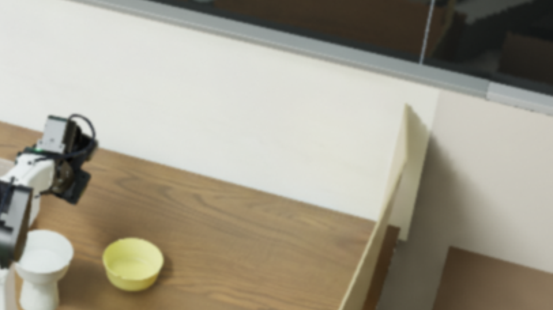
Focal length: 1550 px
* **width of the yellow bowl seen at (134,265):** 0.11 m
